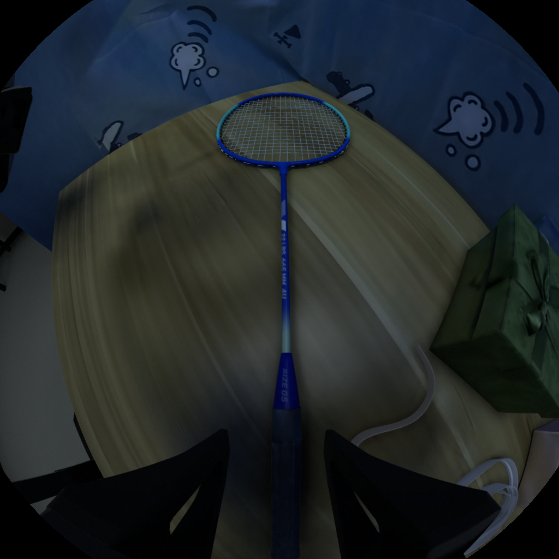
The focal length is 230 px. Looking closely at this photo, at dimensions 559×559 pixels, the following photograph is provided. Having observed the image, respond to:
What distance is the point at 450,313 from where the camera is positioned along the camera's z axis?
0.187 metres

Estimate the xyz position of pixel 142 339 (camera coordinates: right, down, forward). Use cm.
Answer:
(-13.3, 5.8, 19.2)

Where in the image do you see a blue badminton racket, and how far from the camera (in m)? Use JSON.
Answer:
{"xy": [284, 516], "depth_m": 0.114}

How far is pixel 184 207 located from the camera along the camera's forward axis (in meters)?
0.249

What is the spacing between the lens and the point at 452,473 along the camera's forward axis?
131 mm

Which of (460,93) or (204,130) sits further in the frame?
(204,130)

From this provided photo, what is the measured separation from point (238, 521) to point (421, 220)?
380mm

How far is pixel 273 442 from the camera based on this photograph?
145 mm

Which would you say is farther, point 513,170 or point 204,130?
point 204,130

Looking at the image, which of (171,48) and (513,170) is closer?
(513,170)

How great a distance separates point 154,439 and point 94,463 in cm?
46.2

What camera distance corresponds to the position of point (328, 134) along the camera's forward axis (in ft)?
0.995

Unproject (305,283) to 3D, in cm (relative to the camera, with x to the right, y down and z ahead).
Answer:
(2.4, 0.4, 21.2)

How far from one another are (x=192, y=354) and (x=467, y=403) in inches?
11.07

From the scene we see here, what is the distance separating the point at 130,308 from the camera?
0.668ft

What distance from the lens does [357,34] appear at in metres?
0.212

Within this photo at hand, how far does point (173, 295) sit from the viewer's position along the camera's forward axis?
20.9 centimetres

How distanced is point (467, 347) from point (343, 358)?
10.8 cm
